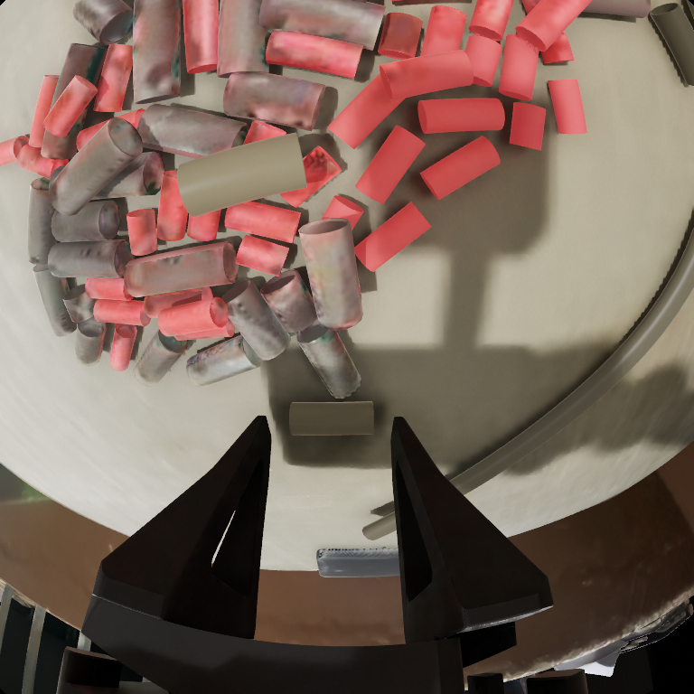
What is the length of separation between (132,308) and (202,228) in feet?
0.13

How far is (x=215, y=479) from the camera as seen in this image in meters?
0.08

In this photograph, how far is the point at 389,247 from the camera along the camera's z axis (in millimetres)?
78

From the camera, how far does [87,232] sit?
0.07 meters

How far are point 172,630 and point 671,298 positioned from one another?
17.2cm

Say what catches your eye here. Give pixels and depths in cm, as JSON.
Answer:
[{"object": "grey tube segment", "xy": [165, 356], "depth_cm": 9.5}, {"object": "long grey tube", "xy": [673, 298], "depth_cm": 8.2}, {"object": "red tube segment", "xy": [248, 253], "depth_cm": 7.9}]

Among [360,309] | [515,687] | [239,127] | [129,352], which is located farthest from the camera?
[515,687]

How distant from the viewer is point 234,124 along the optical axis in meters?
0.06

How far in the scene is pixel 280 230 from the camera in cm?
7.5

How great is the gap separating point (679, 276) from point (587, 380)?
2.30 inches

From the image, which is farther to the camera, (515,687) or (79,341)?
(515,687)

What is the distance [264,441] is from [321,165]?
3.45 inches

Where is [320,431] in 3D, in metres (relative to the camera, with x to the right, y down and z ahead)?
(-0.009, 0.029, 0.114)

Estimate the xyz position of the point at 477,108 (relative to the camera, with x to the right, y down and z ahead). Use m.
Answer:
(0.029, -0.052, 0.057)

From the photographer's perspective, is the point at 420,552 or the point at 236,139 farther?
the point at 420,552

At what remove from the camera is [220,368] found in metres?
0.10

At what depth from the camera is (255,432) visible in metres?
0.10

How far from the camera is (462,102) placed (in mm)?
57
